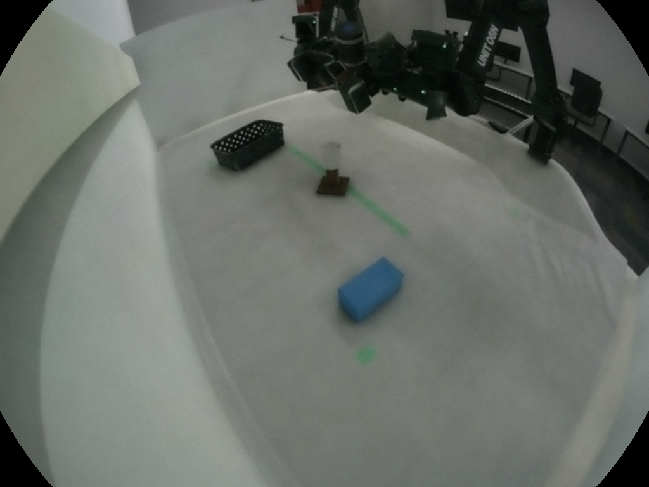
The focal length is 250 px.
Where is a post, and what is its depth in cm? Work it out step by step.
Position in the image: (327, 187)
Edges: (332, 195), (336, 142)
Apparent size = √((336 - 332)² + (195 - 142)²) = 53 px
Real size ≈ 10.5 cm
Depth = focal length × real size / apparent size = 250 × 10.5 / 53 = 49.5 cm
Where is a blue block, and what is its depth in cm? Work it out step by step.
Position in the image: (384, 286)
Edges: (344, 309), (396, 268)
Apparent size = √((396 - 344)² + (309 - 268)²) = 66 px
Real size ≈ 8.8 cm
Depth = focal length × real size / apparent size = 250 × 8.8 / 66 = 33.3 cm
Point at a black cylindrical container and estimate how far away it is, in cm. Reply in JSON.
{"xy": [343, 32], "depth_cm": 32.0}
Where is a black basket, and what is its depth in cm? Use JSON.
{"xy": [240, 158], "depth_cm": 58.6}
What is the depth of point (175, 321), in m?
0.27
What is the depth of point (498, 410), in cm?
21.0
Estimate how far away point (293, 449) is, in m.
0.22
